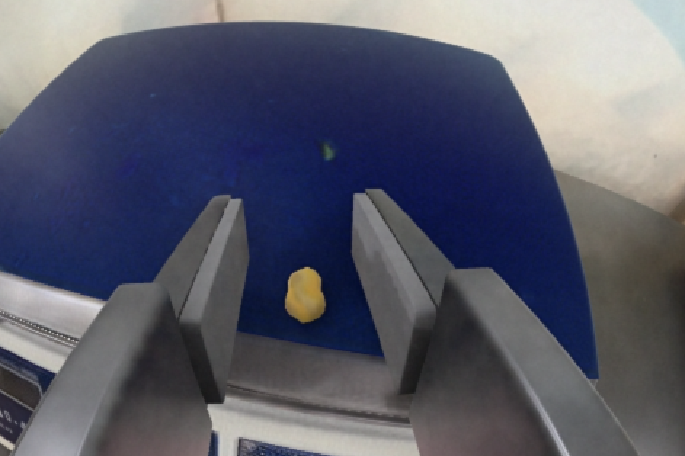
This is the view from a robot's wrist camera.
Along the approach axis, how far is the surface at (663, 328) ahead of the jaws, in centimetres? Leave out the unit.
4.7
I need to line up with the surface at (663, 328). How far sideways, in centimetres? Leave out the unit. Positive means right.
35.5
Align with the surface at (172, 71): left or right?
left
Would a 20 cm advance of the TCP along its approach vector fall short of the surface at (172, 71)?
No.
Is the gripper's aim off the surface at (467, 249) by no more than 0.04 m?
No.
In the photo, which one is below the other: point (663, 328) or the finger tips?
Point (663, 328).
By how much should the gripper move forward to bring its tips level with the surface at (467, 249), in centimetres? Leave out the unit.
0.9
